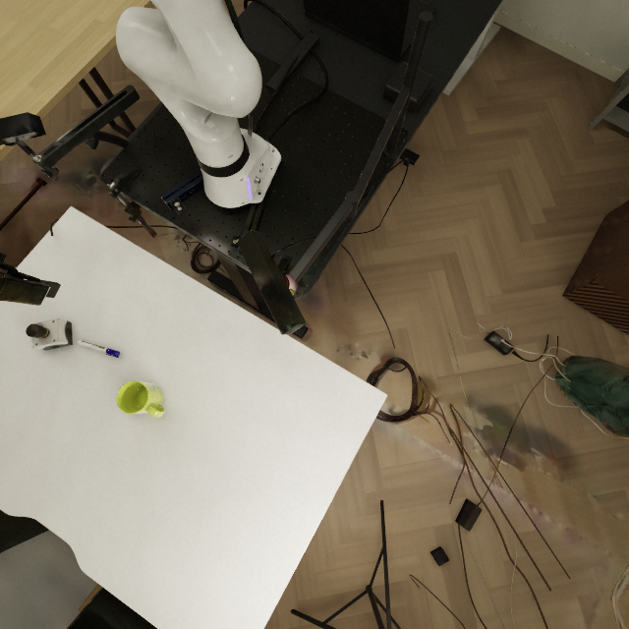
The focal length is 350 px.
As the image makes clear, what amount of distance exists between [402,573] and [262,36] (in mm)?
2131

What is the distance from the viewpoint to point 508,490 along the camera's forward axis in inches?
63.93

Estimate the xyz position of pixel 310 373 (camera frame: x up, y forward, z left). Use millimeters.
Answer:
(-176, 1040, 13)

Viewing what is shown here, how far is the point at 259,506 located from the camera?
949 mm

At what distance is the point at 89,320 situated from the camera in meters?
1.073

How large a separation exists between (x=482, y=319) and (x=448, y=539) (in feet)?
3.439

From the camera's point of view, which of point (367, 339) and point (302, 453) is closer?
point (302, 453)

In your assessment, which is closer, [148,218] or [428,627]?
[428,627]

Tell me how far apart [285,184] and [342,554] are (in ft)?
5.097

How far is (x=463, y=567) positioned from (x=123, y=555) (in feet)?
4.599

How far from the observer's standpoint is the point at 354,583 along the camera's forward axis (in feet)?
5.008

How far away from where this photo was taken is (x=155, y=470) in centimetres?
96.8

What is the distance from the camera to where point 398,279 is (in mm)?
1882

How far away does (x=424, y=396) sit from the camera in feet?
5.672

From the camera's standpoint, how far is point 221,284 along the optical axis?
1773 millimetres

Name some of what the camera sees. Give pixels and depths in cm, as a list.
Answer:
- power brick (467,512): 157.2 cm
- emergency stop button box (52,335): 100.2 cm
- yellow green cup (143,402): 100.8 cm

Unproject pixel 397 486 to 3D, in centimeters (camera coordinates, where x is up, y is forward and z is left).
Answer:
(-79.9, 162.5, -38.5)

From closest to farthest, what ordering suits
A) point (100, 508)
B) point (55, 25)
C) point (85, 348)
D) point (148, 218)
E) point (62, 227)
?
point (100, 508) < point (85, 348) < point (62, 227) < point (55, 25) < point (148, 218)
